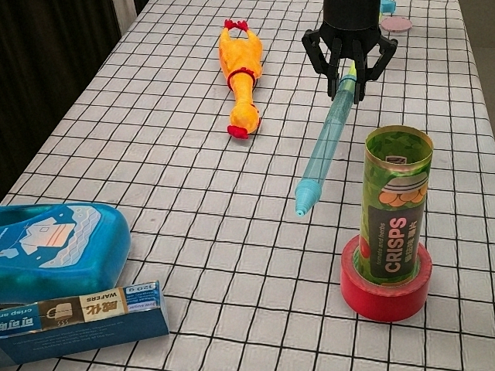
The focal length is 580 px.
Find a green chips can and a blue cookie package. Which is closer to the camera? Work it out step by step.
Green chips can: pixel (405, 168), depth ≈ 52.0 cm
Blue cookie package: pixel (25, 330), depth ≈ 57.9 cm
Depths: 52.0 < 57.9
Closer: green chips can
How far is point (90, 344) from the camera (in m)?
0.61
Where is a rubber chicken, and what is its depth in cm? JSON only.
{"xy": [237, 67], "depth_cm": 98.2}
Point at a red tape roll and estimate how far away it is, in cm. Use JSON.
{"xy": [407, 300], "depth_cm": 61.6}
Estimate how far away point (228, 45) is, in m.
1.02
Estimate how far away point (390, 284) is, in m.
0.62
